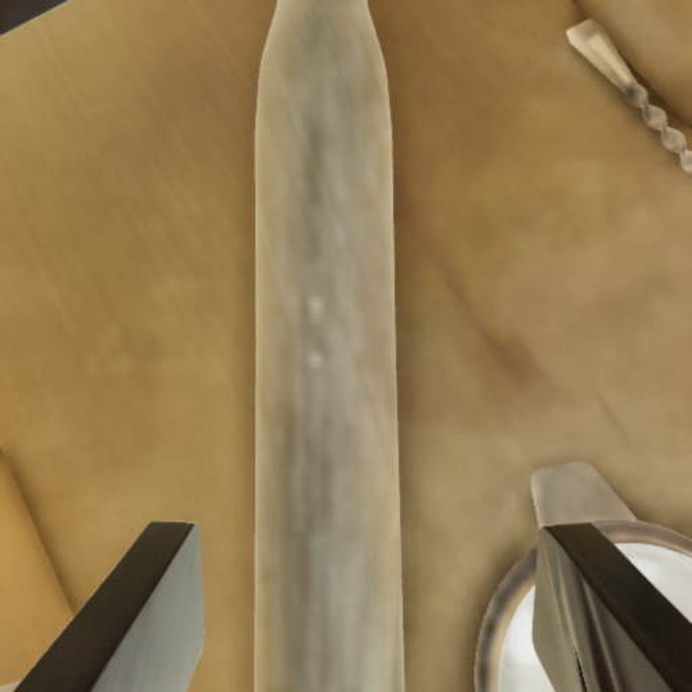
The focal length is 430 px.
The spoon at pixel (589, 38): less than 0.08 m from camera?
No
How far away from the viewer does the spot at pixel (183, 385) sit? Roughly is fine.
0.13 m
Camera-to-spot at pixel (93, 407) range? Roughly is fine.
0.13 m
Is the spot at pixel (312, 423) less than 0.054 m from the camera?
No
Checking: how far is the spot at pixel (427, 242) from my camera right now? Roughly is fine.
0.14 m
